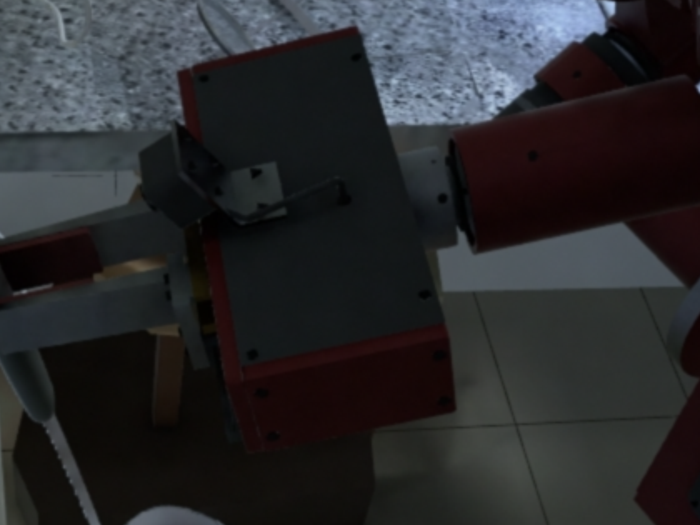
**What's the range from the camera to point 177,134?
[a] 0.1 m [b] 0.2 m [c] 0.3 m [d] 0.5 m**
[d]

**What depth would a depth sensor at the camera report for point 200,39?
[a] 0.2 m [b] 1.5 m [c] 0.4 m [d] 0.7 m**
[b]

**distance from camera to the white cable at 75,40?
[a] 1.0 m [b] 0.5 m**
[a]

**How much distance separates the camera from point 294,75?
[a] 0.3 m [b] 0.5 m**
[b]

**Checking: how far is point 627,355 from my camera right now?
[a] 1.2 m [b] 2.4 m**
[b]

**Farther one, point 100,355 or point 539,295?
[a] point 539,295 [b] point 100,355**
[a]

